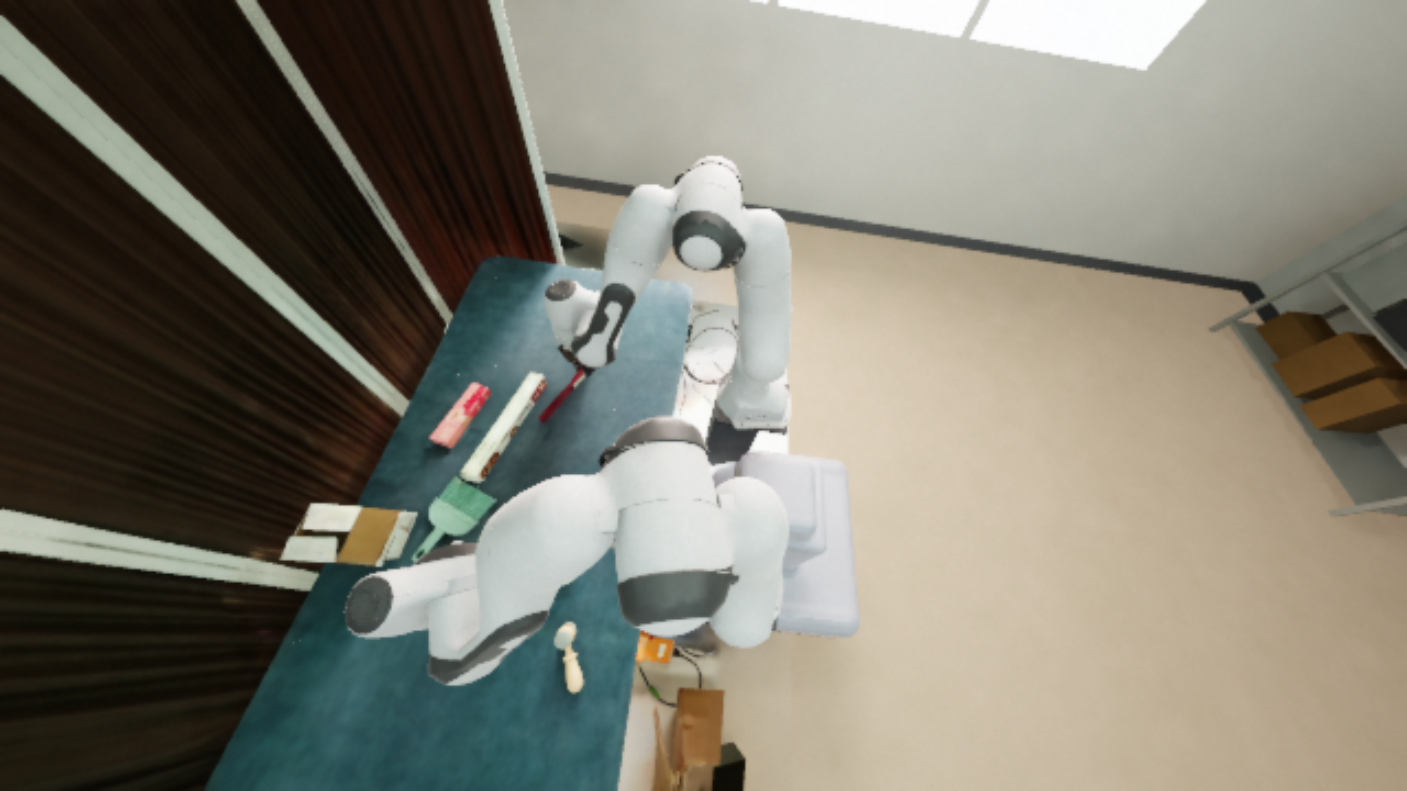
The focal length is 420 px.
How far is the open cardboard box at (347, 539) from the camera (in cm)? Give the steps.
Actual size ≈ 11.1 cm
Opposite edges: (346, 562), (350, 505)
Apparent size = √((350 − 346)² + (562 − 505)²) = 57 px
Distance = focal length × actual size ÷ apparent size = 420 × 11.1 ÷ 57 = 81.8 cm
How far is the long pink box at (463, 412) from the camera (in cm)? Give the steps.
Actual size ≈ 18.0 cm
Opposite edges: (440, 443), (483, 387)
Apparent size = √((483 − 440)² + (443 − 387)²) = 71 px
Distance = focal length × actual size ÷ apparent size = 420 × 18.0 ÷ 71 = 106.5 cm
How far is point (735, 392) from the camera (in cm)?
112.5
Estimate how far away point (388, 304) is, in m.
1.52
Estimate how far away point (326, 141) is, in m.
1.25
